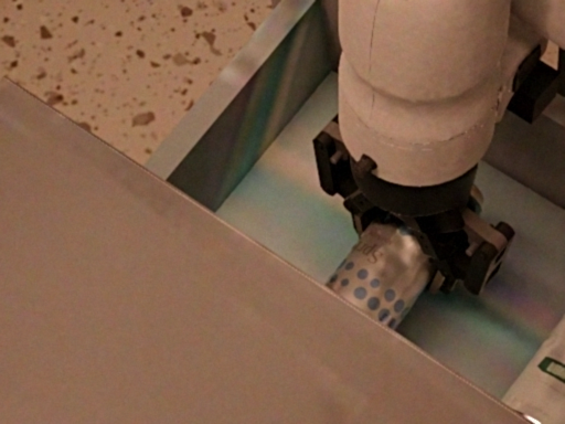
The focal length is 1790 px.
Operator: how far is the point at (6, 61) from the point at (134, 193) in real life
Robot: 109 cm
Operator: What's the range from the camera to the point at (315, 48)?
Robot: 124 cm
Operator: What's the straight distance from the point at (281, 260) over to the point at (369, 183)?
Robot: 8 cm
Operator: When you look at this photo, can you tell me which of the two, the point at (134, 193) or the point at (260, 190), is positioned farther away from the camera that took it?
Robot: the point at (260, 190)
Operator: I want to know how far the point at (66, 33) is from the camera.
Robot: 206 cm
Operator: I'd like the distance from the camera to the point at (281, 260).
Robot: 98 cm
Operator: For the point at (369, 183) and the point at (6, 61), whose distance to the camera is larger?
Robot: the point at (6, 61)
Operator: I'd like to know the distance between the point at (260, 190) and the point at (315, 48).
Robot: 11 cm
